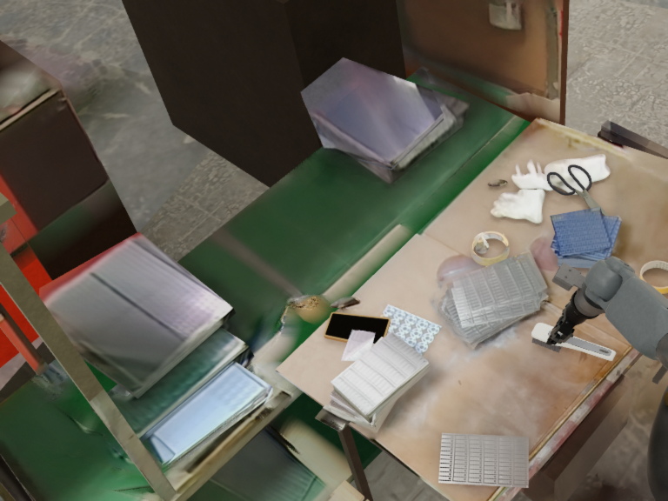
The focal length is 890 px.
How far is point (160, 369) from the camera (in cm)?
222.6
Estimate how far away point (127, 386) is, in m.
2.21
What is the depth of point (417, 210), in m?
2.54
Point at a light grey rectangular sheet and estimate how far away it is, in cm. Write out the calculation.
Location: (483, 458)
Edge pixels: (440, 457), (528, 462)
Size in the image = sqrt((528 - 440)**2 + (462 - 457)**2) = 88 px
True size ~ 19.1 cm
Depth = focal length * true size / size in the image = 890 * 19.1 / 88 = 193.2 cm
